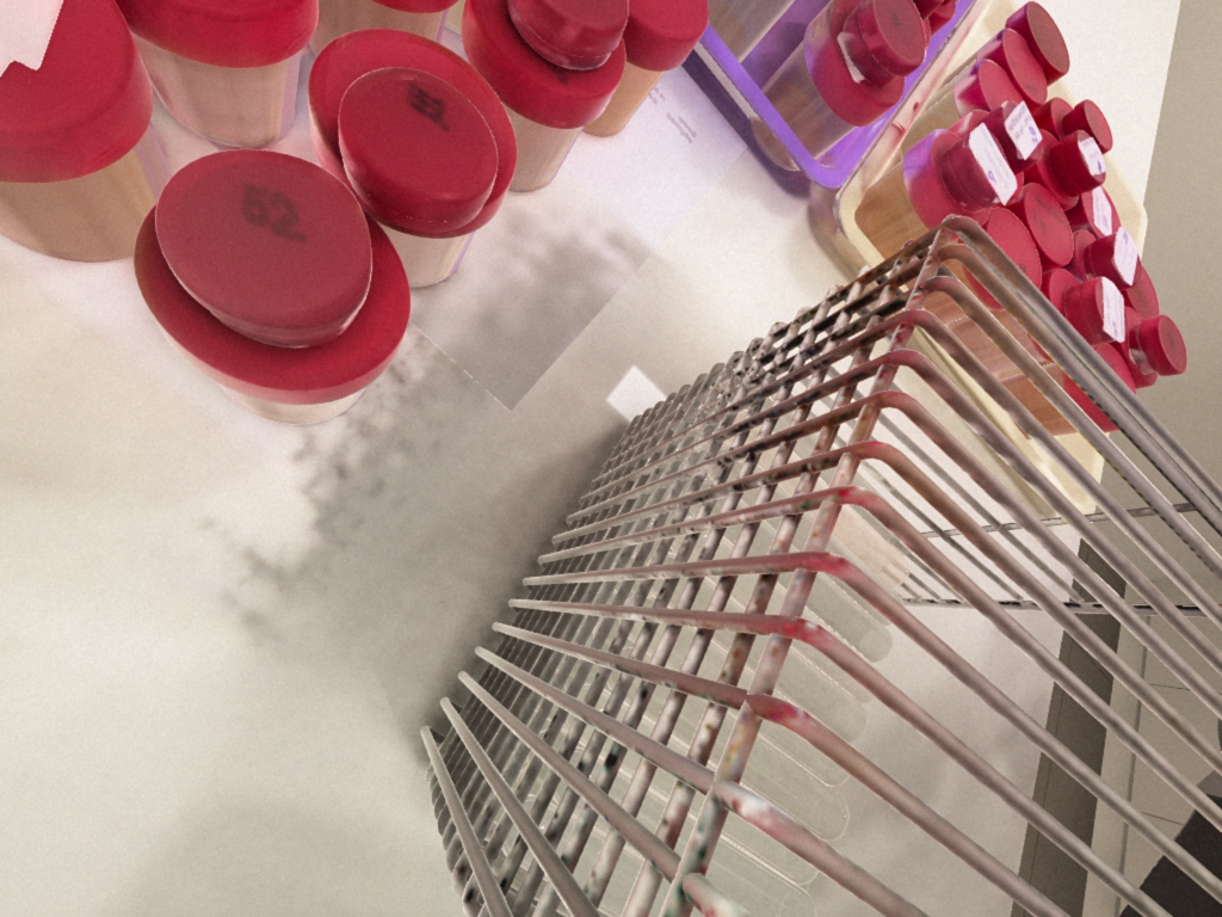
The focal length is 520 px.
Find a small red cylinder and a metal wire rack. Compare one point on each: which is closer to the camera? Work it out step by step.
Small red cylinder: pixel (298, 262), depth ≈ 10.7 cm
Metal wire rack: pixel (536, 631), depth ≈ 14.9 cm
Comparison: 10.7 < 14.9
Answer: small red cylinder
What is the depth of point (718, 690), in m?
0.06
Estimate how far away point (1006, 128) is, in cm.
27.7
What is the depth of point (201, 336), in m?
0.11
